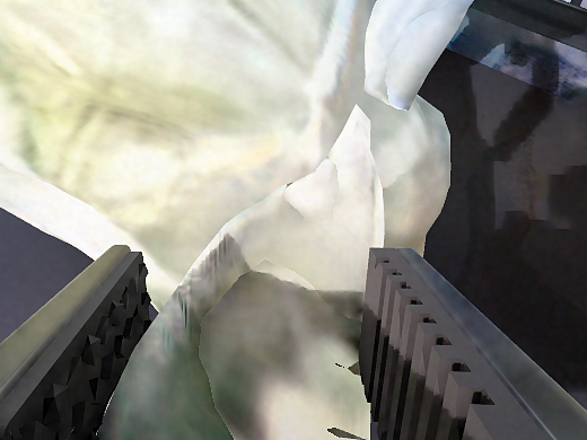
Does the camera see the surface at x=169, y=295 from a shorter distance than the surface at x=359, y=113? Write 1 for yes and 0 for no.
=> 0
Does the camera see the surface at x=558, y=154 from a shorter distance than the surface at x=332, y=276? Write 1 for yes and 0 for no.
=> 0
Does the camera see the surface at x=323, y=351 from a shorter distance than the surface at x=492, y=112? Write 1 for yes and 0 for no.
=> 1
